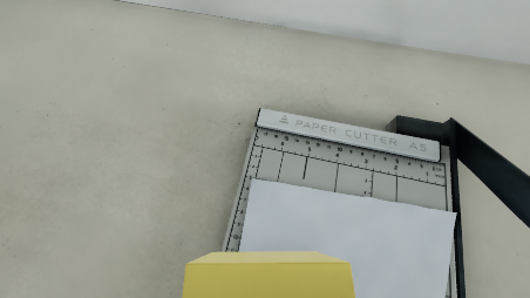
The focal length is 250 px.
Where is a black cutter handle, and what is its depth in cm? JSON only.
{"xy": [527, 207], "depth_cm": 15.0}
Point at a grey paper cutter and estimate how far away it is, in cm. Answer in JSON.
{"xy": [296, 144], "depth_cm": 23.6}
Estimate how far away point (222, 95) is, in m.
0.302
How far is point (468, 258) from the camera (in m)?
0.218
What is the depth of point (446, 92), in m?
0.280
